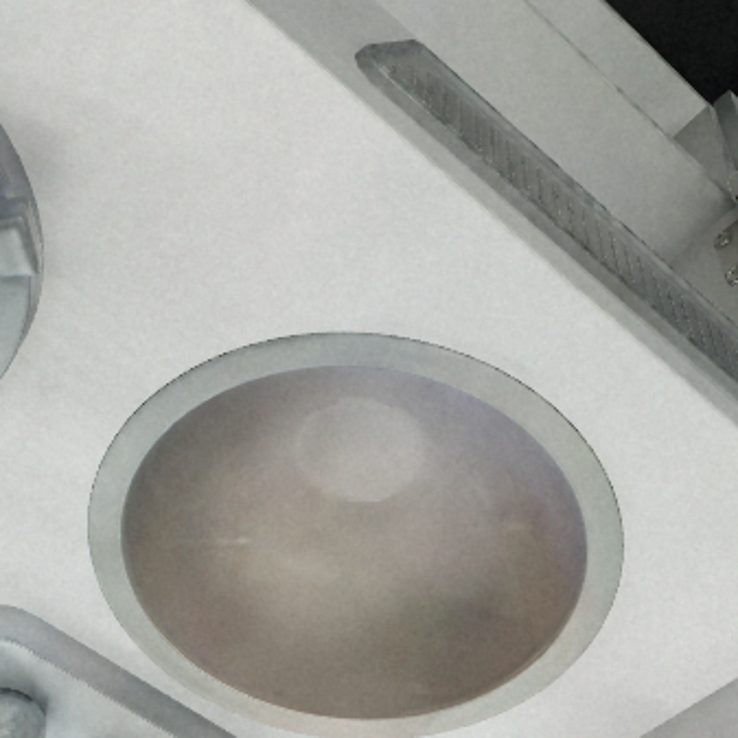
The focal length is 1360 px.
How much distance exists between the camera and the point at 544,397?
1.253ft

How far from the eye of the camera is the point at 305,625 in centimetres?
47.5

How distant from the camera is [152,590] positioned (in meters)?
0.440

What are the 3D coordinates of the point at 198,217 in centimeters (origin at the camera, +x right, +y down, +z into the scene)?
(-4.4, -3.8, 35.7)

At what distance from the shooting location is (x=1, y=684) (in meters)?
0.436

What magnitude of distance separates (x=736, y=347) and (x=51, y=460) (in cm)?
21.6

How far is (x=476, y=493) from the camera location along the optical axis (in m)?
0.463

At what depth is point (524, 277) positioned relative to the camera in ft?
1.188

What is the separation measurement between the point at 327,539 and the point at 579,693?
103mm

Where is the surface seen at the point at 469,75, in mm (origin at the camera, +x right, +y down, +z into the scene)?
(43, -125, 613)

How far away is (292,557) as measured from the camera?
1.569 feet

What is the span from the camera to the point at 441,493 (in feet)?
1.540

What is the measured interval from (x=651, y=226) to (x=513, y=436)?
0.242m

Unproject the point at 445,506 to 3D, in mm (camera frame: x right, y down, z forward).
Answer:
(26, 48, 470)

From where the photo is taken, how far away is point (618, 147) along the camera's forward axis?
627 mm
